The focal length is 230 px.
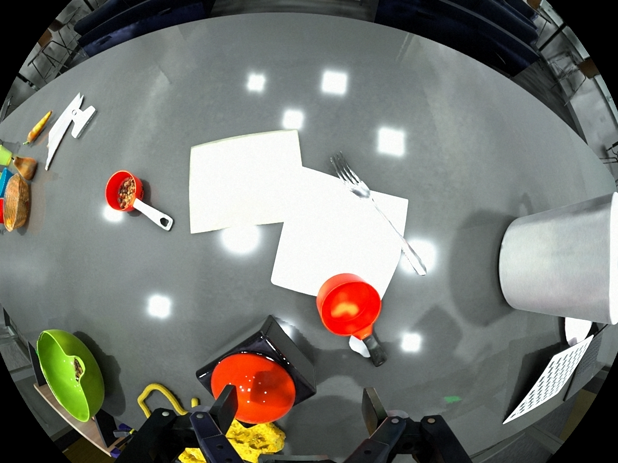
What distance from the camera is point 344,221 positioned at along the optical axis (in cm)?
29.5

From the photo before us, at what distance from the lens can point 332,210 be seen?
296mm

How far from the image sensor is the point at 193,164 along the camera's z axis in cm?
30.1

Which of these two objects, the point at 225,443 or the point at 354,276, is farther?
the point at 354,276

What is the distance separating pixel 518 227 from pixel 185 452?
0.653 meters

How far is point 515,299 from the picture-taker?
0.813 ft

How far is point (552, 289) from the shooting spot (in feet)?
0.558

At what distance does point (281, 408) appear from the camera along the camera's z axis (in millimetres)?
171

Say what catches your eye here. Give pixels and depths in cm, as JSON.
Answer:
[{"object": "black box", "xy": [260, 393], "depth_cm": 16.6}, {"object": "paper", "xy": [251, 197], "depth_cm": 29.7}, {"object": "silver fork", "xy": [358, 189], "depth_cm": 29.8}, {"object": "lime green mixing bowl", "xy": [80, 349], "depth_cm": 21.6}, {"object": "measuring cup", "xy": [353, 296], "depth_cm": 27.5}]

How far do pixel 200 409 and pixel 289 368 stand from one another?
122 mm

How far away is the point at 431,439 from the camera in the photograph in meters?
0.062

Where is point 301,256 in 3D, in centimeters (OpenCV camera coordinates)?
(-1.0, 3.2, 28.8)

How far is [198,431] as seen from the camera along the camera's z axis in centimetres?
6.9

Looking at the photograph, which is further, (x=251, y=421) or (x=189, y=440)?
(x=251, y=421)

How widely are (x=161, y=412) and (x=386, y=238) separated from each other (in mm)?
297

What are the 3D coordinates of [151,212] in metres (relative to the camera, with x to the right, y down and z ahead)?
(-0.227, -0.028, 0.275)

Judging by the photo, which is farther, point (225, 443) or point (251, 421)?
point (251, 421)

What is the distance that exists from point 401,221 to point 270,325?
8.56 inches
